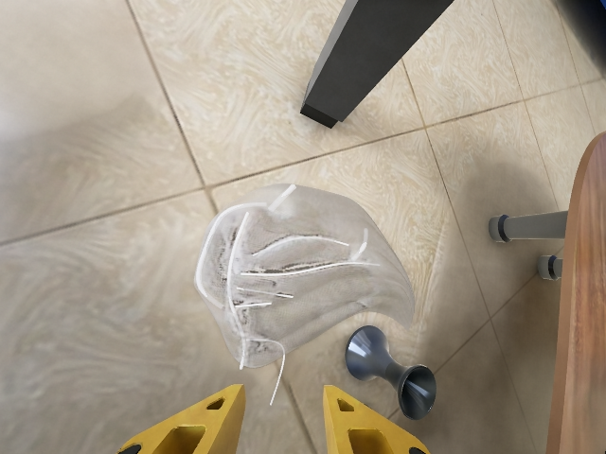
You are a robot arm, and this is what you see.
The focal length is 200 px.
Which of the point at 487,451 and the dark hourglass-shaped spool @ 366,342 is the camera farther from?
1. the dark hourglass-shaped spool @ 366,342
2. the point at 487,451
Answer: 2
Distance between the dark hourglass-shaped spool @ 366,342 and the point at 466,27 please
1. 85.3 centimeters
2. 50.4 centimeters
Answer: 2
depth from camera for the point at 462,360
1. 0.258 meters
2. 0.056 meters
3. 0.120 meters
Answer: 1
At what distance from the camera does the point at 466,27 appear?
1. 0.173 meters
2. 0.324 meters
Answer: 2
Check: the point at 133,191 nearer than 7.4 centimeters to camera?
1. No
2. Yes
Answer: 1
